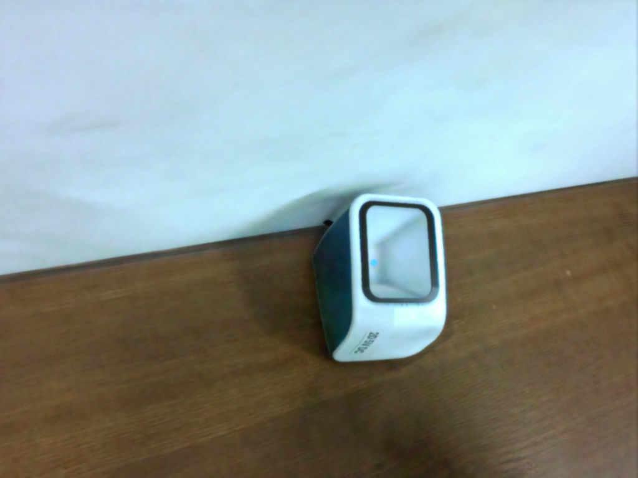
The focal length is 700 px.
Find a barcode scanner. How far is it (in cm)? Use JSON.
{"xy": [377, 314], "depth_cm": 53.5}
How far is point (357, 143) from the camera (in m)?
0.509
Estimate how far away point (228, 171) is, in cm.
47.2
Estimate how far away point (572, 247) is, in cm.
78.0
